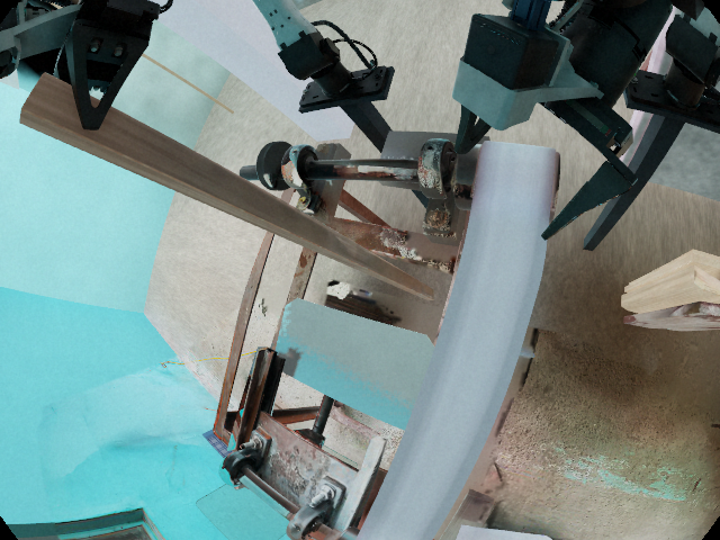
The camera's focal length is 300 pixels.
- nearer item, the reflective rectangular sheet at pixel (350, 372) vs pixel (537, 281): pixel (537, 281)
- the brown wooden stick at pixel (212, 188) → the reflective rectangular sheet at pixel (350, 372) length: 42.9 centimeters
- the paint-peeled wooden plank at pixel (673, 314) depth estimate: 45.6 centimeters
- estimated depth of the brown wooden stick at pixel (212, 188): 23.4 centimeters
- farther-by pixel (296, 361) vs the white sanding belt at pixel (432, 428): 29.9 centimeters
- closer to camera (pixel (626, 98) vs pixel (411, 235)): pixel (626, 98)
- camera range to pixel (465, 171): 37.5 centimeters
